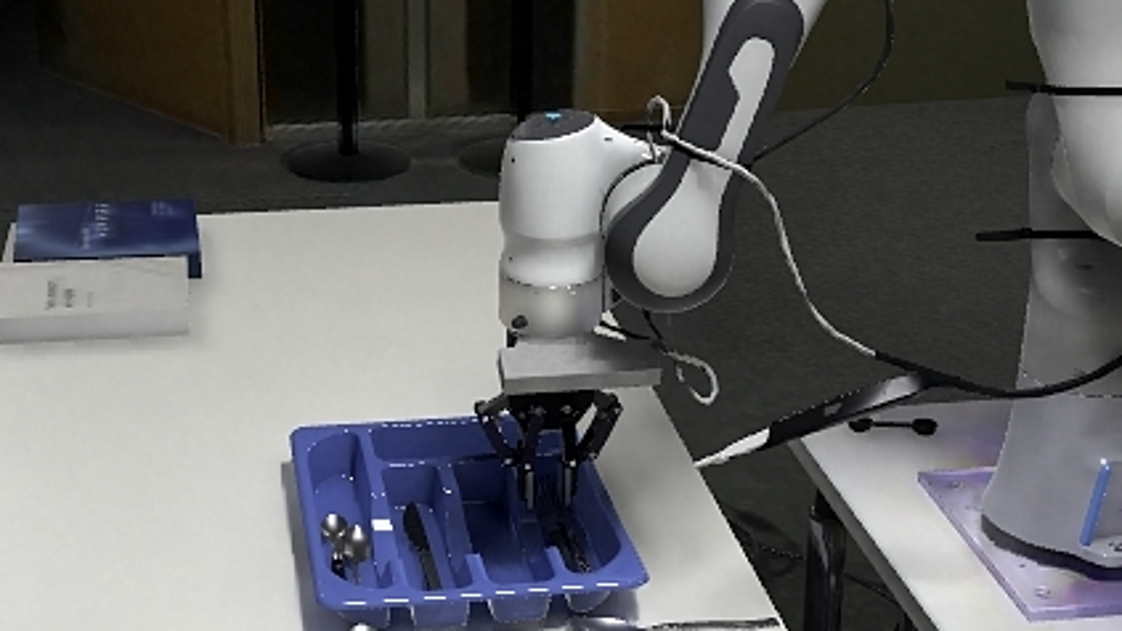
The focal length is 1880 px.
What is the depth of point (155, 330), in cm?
220.0
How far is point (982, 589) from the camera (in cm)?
161.2
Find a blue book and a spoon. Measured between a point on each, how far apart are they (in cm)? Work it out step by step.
Blue book: at (41, 245), depth ~ 239.2 cm
Spoon: at (584, 624), depth ~ 159.5 cm
Difference across the image ~ 72.0 cm
Depth difference = 239.2 - 159.5 = 79.7 cm
Straight-line distance = sqrt(difference across the image**2 + depth difference**2) = sqrt(72.0**2 + 79.7**2) = 107.4 cm
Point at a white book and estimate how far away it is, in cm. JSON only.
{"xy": [99, 300], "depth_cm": 222.0}
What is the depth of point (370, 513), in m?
1.744
